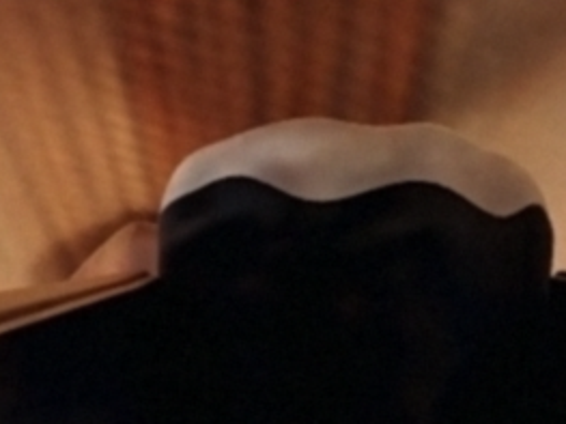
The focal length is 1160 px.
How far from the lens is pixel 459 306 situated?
84 mm

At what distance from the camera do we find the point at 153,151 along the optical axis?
12.7cm

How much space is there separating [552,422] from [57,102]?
0.191ft

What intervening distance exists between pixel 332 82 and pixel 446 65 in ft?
0.04

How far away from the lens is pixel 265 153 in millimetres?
88

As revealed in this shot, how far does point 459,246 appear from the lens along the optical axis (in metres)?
0.09

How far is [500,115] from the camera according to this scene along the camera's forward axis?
4.75 inches

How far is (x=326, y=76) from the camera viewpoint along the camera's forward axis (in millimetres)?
114

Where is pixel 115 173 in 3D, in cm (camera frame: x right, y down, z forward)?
(-1.9, -0.4, 13.1)

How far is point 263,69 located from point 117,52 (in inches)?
0.56

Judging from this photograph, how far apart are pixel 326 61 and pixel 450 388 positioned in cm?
4.2

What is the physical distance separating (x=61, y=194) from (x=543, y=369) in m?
0.07

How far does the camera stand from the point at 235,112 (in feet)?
0.39

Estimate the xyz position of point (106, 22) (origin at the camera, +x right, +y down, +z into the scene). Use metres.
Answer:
(-0.016, -0.017, 0.106)

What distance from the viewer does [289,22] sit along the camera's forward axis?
10.6 cm

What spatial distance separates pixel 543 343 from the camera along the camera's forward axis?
0.09 meters

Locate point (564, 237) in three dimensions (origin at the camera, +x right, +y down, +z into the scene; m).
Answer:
(0.036, 0.003, 0.146)
